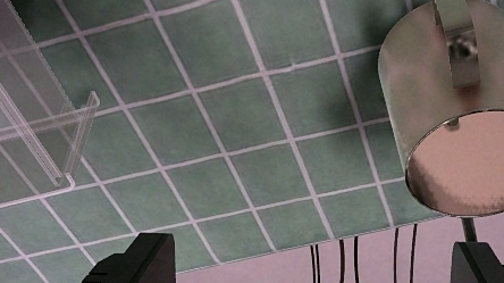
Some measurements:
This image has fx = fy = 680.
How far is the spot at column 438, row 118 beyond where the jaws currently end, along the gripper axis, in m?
0.123
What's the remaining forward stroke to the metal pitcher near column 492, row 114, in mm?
201
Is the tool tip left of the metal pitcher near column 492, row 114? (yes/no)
Yes
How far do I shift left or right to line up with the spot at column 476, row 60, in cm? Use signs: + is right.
+6.0
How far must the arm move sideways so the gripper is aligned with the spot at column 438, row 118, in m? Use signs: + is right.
+0.047
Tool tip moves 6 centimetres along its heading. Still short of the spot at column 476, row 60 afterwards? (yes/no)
Yes
